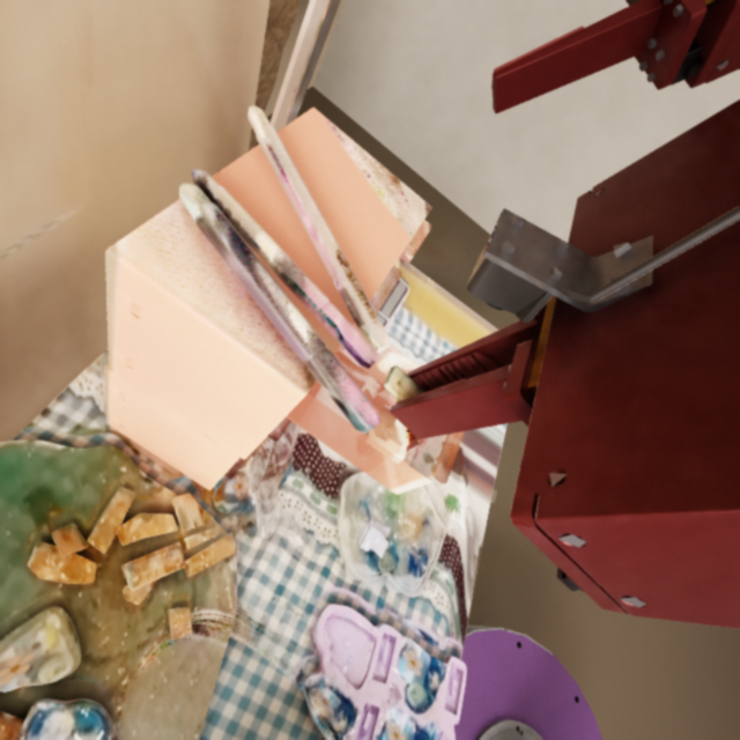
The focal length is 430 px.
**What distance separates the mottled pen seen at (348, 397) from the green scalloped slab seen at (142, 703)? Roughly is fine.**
0.28 m

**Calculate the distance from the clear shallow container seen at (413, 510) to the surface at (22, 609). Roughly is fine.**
0.32 m

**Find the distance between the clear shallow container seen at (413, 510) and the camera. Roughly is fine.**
0.46 m

